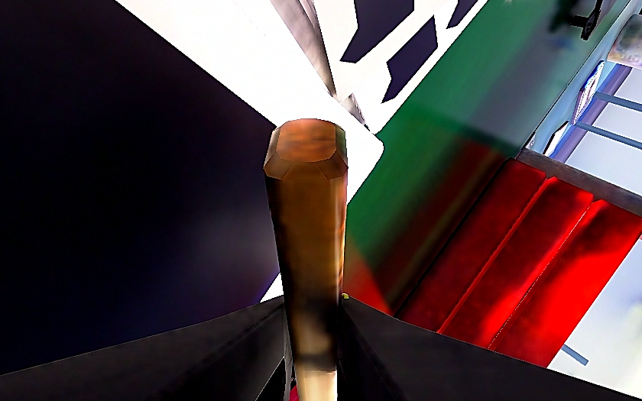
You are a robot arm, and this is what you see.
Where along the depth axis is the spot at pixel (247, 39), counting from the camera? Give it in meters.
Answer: 0.082m.
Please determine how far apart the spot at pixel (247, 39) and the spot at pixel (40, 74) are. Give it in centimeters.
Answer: Roughly 4.2cm.
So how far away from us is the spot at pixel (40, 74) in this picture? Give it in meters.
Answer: Approximately 0.059m.
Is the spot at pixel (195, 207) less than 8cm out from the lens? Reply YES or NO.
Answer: NO
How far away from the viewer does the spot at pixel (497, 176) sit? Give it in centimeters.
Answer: 55.0cm from the camera.
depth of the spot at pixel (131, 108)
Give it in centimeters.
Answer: Close to 7.2cm.
